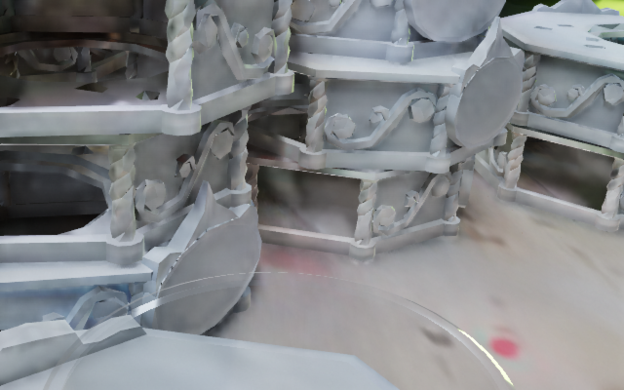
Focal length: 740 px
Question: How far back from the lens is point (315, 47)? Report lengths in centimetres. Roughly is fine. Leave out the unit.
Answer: 26

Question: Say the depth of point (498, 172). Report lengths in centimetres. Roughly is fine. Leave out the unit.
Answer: 35

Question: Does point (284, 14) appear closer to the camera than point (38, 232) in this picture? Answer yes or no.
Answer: yes

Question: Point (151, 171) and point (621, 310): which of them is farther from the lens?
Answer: point (621, 310)

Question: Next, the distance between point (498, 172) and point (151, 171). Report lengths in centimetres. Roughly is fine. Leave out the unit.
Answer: 20

